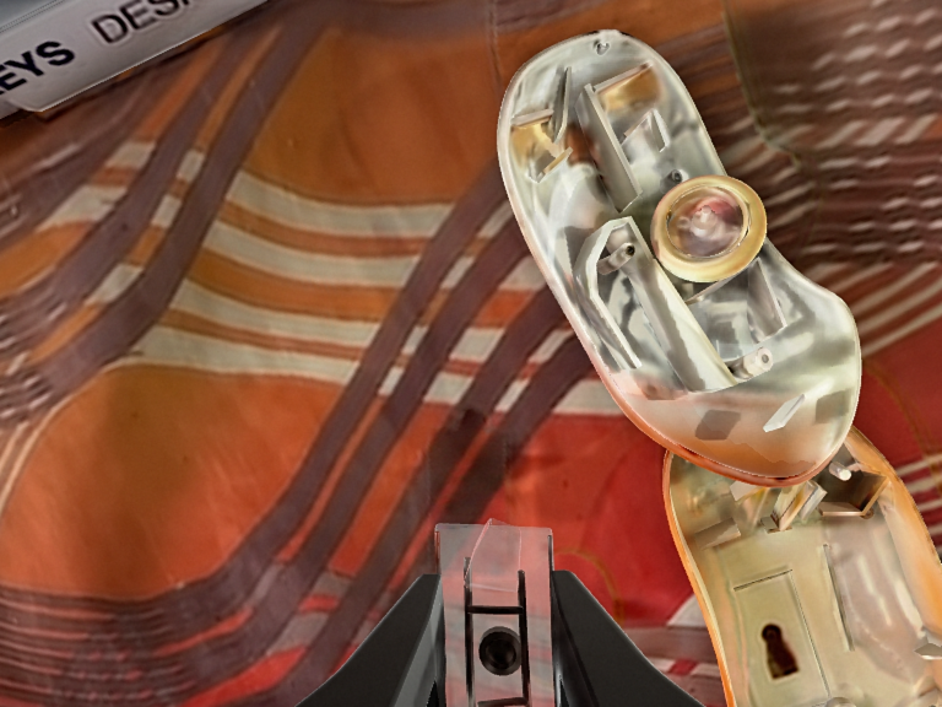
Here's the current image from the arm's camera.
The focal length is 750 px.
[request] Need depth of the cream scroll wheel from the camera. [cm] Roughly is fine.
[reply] 16
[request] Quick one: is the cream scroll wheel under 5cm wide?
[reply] Yes
